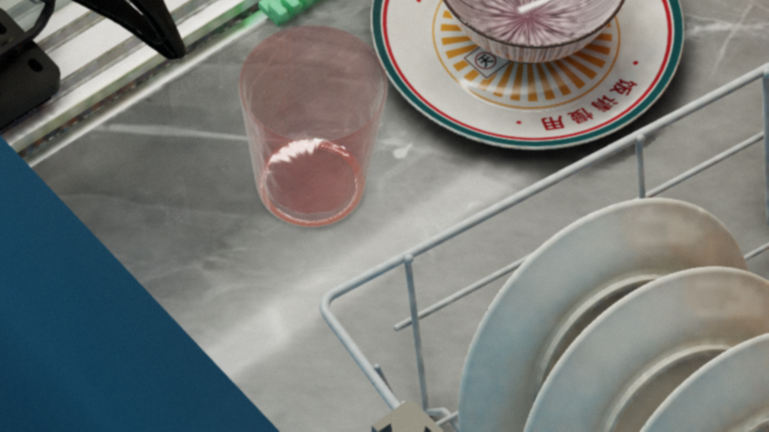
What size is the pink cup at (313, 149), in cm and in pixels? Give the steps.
Actual span ≈ 11.4 cm
Endpoints: (313, 25), (313, 226)
Span in the image = 226 - 25 = 201 px
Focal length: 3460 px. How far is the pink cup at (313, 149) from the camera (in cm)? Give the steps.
Depth = focal length * actual span / span in the image = 3460 * 11.4 / 201 = 196.2 cm
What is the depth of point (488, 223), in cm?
192.9
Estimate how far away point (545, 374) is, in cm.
173.4
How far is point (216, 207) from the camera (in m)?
1.934
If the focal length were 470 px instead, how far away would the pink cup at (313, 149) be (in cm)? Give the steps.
Depth = focal length * actual span / span in the image = 470 * 11.4 / 201 = 26.7 cm
